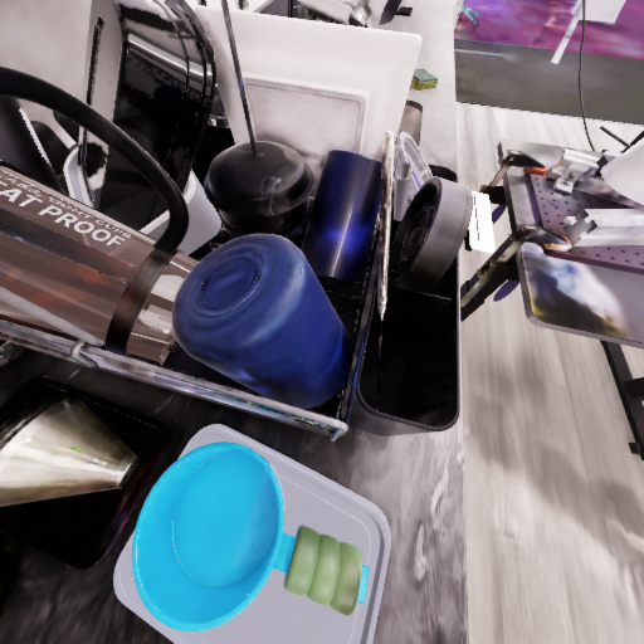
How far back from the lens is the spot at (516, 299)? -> 142.1 cm
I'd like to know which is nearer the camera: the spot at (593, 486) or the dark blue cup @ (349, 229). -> the dark blue cup @ (349, 229)
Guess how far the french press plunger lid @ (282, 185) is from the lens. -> 20.6 cm
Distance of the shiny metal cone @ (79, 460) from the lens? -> 21.1 cm
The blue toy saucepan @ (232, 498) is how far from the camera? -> 24.2 cm
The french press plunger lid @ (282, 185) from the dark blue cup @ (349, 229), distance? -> 6.9 cm
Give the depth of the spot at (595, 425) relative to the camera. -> 110.6 cm
